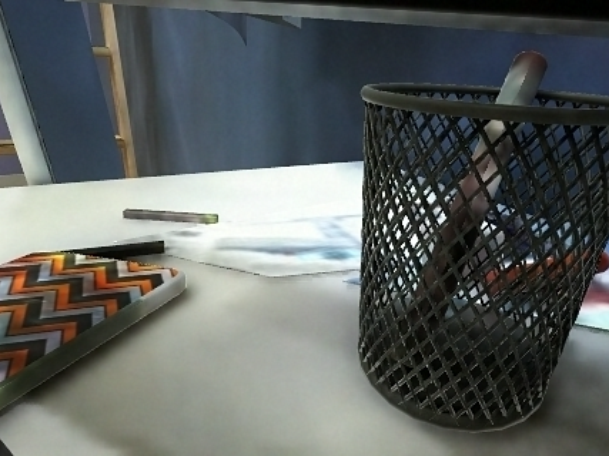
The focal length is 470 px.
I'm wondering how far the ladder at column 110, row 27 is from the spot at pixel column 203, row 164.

52.8 centimetres

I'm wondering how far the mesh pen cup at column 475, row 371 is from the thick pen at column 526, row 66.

11.7 centimetres

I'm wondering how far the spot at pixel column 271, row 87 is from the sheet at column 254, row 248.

54.1 centimetres

